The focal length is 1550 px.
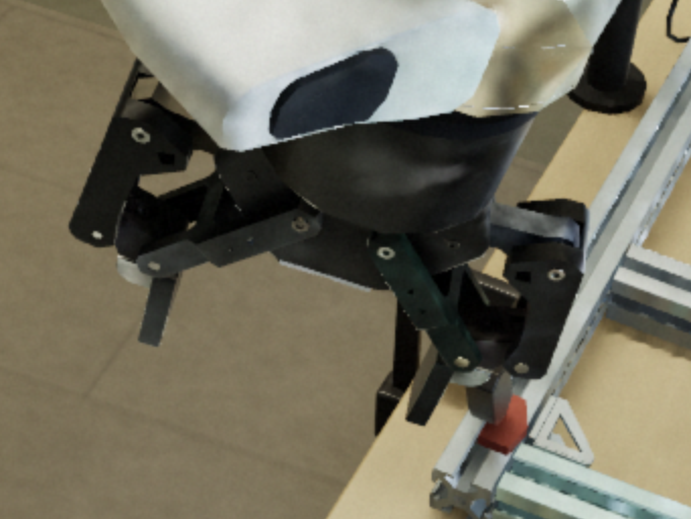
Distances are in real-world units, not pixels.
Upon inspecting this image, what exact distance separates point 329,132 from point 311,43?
2.51 inches

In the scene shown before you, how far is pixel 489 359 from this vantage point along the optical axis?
50.4 cm

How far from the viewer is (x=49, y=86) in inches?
91.79

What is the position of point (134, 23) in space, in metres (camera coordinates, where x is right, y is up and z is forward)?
(-0.045, 0.051, 0.356)

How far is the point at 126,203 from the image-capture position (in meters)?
0.49

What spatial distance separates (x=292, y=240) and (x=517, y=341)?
7.9 cm

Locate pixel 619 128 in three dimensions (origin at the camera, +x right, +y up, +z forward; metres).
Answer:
(0.208, 0.100, 1.179)

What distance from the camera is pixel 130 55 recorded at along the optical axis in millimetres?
2389

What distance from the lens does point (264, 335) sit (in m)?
2.00

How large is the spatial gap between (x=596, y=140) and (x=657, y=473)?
0.31 m

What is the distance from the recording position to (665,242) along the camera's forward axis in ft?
3.59

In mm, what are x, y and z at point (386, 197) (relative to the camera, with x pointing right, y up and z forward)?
(11, 16, 417)

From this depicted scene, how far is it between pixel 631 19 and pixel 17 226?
1173 millimetres

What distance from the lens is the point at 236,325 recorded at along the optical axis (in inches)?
79.36

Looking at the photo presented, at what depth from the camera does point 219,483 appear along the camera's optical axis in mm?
1838

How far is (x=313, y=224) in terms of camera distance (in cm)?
45.9
